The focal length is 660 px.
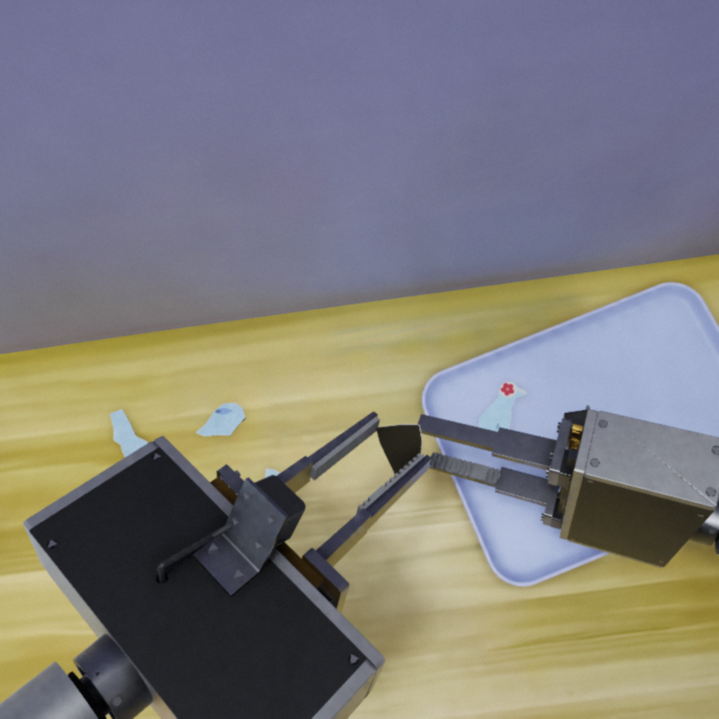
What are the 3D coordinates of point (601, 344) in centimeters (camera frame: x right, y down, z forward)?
(23.9, -1.5, 65.7)

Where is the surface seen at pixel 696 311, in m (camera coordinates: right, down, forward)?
(0.333, -0.048, 0.656)

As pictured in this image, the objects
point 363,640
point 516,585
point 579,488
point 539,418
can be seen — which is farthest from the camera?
point 539,418

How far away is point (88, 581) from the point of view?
29.3 centimetres

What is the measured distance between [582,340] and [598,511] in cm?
25.8

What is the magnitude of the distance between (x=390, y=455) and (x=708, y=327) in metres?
0.415

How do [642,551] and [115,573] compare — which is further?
[642,551]

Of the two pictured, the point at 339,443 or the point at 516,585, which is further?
the point at 516,585

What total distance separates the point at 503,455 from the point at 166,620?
0.243m

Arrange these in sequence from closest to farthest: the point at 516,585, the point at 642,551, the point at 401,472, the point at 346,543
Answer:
1. the point at 346,543
2. the point at 401,472
3. the point at 642,551
4. the point at 516,585

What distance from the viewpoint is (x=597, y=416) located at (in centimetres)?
40.5

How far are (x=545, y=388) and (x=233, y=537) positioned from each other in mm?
418

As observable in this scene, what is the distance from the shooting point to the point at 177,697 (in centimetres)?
26.6

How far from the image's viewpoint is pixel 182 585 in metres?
0.297

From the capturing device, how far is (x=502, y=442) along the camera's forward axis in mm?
448

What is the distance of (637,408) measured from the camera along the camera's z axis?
63.8cm

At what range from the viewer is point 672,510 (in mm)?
392

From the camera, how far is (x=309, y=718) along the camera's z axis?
0.267 m

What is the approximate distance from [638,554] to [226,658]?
1.113 ft

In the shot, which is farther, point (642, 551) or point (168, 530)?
point (642, 551)

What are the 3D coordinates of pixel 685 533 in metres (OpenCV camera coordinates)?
(0.205, 0.109, 0.418)

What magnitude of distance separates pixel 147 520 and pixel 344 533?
97 mm

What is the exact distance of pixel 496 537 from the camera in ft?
2.018
